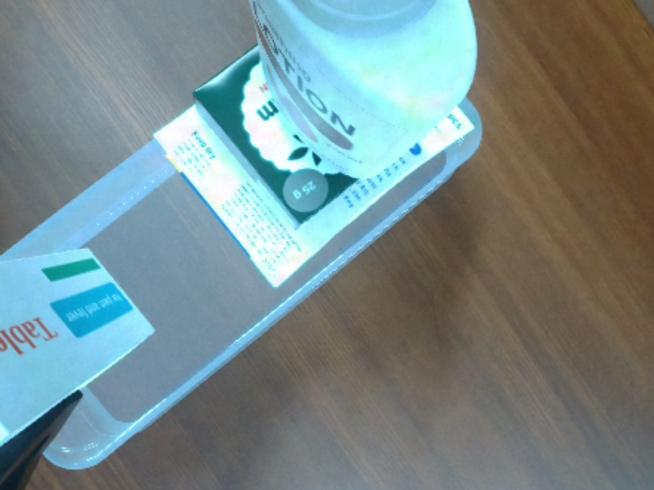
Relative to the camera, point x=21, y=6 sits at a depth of 36.6 cm.
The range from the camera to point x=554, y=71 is 39.2 cm.
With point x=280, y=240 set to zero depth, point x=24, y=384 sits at -5.9 cm.
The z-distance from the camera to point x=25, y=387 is 14.8 cm.
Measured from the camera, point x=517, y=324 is 38.7 cm away.
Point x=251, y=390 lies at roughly 37.4 cm from the camera.
